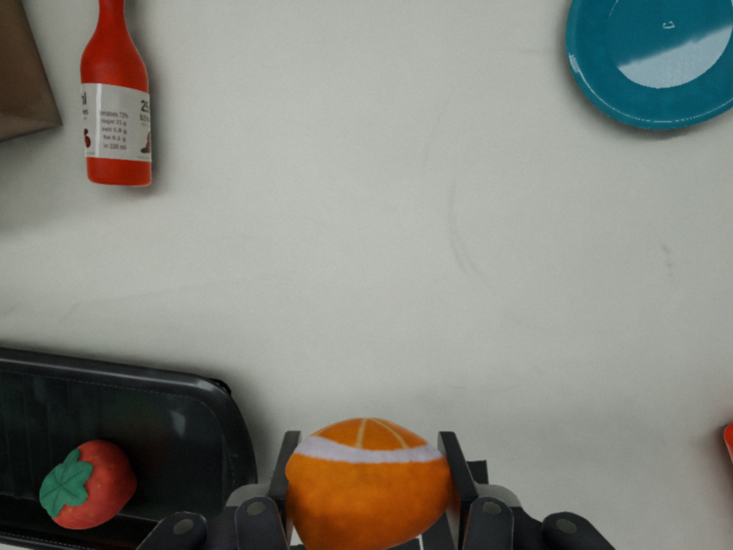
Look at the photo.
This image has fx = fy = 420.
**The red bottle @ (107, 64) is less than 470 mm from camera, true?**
Yes

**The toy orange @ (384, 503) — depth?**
124 mm.

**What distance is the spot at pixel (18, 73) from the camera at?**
The spot at pixel (18, 73) sits about 235 mm away.

